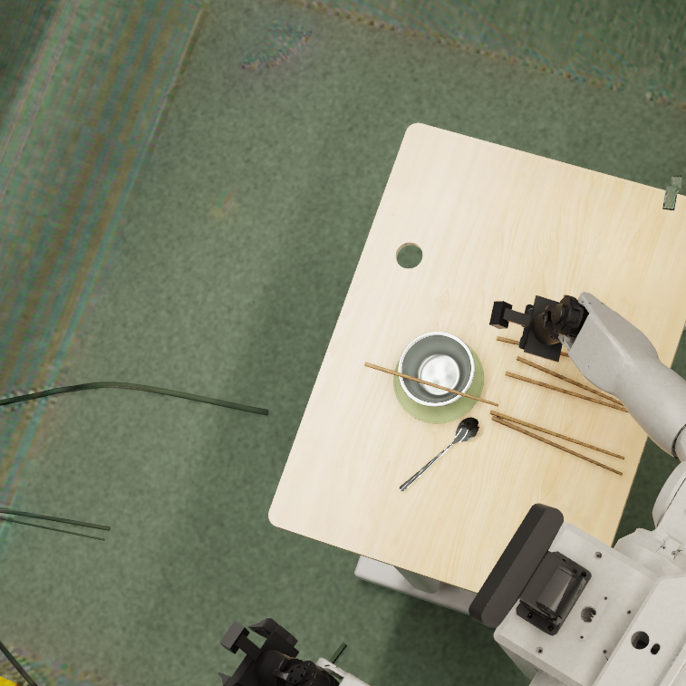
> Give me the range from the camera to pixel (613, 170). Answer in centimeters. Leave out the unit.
471
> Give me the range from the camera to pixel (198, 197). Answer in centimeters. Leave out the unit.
486
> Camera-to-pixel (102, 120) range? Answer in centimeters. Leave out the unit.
495
